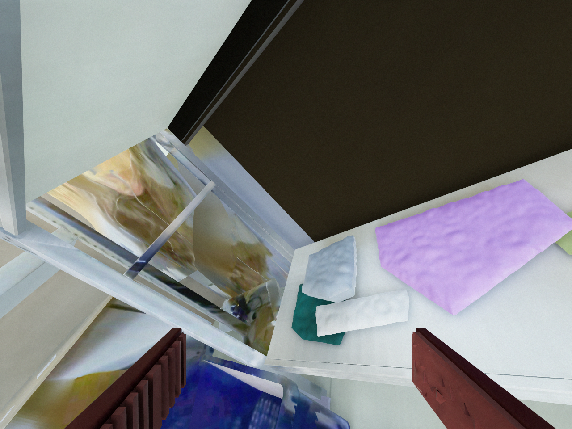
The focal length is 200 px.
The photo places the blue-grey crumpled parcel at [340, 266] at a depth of 48 centimeters.
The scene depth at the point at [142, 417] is 6 centimeters.
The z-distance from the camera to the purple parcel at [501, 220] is 37 centimeters.
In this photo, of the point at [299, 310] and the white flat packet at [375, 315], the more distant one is the point at [299, 310].
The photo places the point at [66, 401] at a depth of 42 centimeters.
